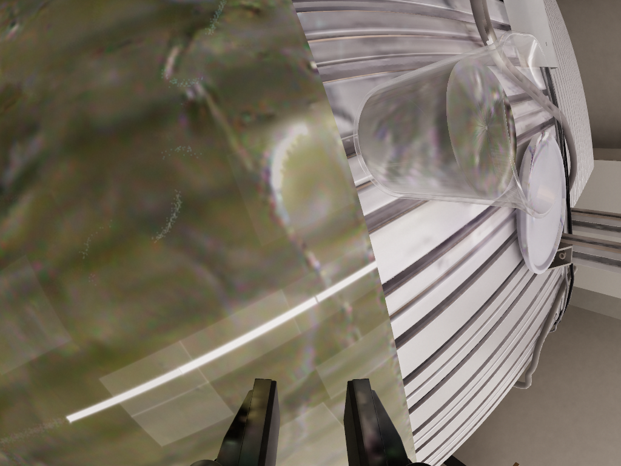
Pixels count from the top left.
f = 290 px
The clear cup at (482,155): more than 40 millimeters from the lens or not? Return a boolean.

True

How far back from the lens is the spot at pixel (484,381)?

253 millimeters

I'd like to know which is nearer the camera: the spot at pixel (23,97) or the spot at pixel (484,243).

The spot at pixel (23,97)

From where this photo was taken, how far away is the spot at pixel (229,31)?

101 millimeters

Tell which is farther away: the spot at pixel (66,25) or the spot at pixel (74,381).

The spot at pixel (74,381)

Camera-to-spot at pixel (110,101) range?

86 millimeters

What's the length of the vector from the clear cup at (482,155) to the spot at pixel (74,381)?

185 millimeters

